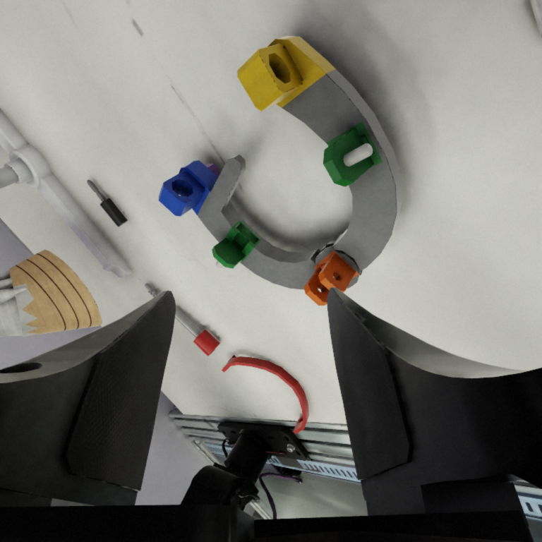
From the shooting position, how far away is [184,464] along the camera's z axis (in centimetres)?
82.8

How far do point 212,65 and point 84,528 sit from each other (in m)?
0.294

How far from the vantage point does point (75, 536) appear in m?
0.027

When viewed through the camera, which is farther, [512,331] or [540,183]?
[512,331]

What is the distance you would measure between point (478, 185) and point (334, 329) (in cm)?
15.3

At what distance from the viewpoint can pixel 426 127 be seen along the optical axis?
0.214 m

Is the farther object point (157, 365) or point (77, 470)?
point (157, 365)

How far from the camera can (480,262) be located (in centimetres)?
24.5

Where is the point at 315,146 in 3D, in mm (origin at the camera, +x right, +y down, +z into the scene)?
(33, -93, 257)

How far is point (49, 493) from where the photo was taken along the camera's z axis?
0.068 meters

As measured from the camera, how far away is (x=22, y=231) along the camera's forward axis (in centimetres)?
63.0

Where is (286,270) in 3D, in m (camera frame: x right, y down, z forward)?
(0.013, 0.000, 0.294)

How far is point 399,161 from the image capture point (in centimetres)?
23.3

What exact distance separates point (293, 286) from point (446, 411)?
0.241 metres

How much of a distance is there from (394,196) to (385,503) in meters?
0.166

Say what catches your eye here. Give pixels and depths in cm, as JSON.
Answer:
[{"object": "blue lug", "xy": [190, 188], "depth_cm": 28.2}, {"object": "orange fastener", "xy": [339, 267], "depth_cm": 25.0}, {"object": "clip", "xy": [340, 157], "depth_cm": 19.1}]

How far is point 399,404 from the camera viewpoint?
0.259ft
